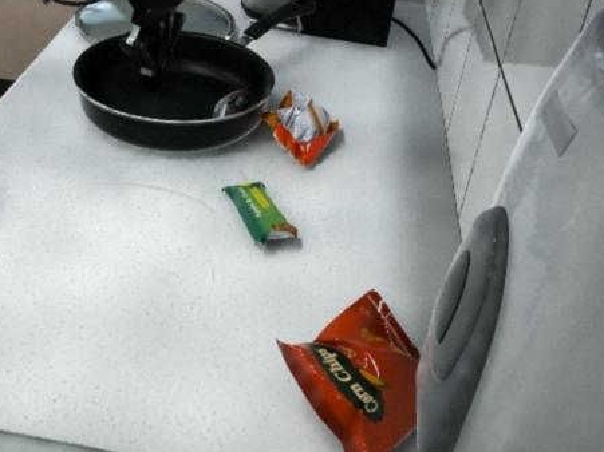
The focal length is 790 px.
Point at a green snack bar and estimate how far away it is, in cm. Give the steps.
Pixel: (253, 209)
Edge pixels: (245, 224), (272, 203)
Size in pixels = √((272 − 245)² + (224 − 203)²) = 34 px
Actual size ≈ 4.0 cm
Depth = focal length × actual size / size in pixels = 790 × 4.0 / 34 = 92.9 cm
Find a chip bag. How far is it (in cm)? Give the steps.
Pixel: (291, 125)
Edge pixels: (280, 107), (324, 147)
Size in pixels = √((324 − 280)² + (147 − 107)²) = 59 px
Actual size ≈ 7.8 cm
Depth = focal length × actual size / size in pixels = 790 × 7.8 / 59 = 104.4 cm
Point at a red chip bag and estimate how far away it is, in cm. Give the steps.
Pixel: (363, 388)
Edge pixels: (328, 323), (404, 438)
Size in pixels = √((404 − 328)² + (438 − 323)²) = 138 px
Actual size ≈ 11.5 cm
Depth = focal length × actual size / size in pixels = 790 × 11.5 / 138 = 65.8 cm
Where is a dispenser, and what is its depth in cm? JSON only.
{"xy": [462, 348], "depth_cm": 37.6}
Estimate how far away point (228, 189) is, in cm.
93.7
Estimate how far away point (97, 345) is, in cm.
72.9
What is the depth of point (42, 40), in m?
2.742
